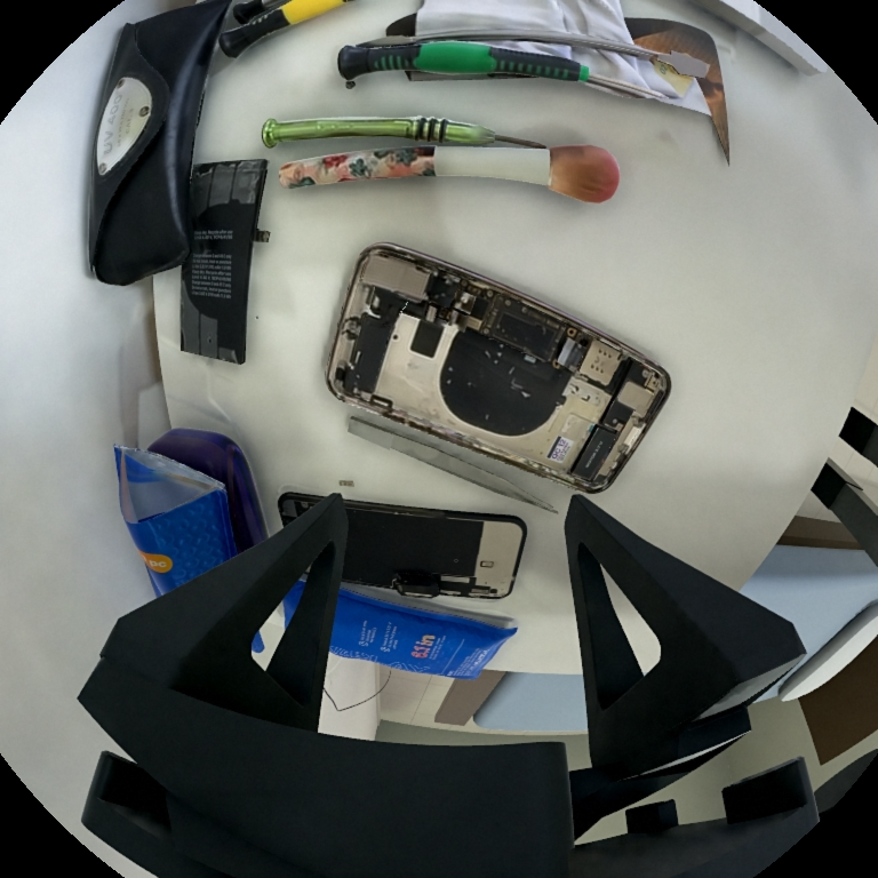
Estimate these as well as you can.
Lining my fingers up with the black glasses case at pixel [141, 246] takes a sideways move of 153mm left.
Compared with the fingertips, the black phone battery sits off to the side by 109mm left.
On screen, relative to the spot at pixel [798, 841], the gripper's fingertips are higher.
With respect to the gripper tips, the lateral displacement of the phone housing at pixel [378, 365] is 34mm left.
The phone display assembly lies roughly 120mm from the fingertips.
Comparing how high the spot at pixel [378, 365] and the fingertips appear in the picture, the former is higher.
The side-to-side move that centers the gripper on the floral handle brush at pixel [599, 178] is 48mm right.
